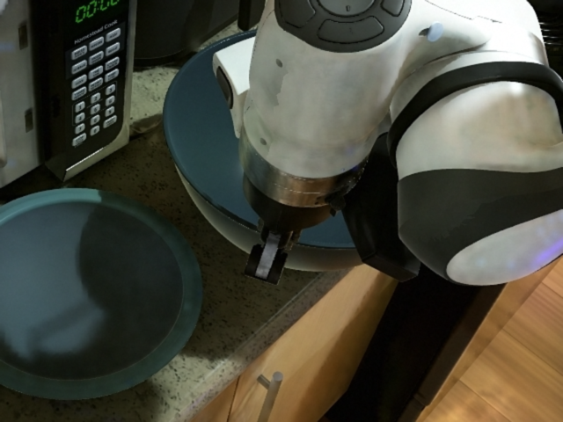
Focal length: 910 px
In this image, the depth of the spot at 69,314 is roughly 838 mm.
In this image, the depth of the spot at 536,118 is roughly 495 mm.
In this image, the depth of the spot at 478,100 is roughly 493 mm.
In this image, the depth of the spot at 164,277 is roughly 846 mm.
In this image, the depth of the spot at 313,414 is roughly 1531 mm.
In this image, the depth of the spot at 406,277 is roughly 616 mm.
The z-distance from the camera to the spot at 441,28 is 489 mm.
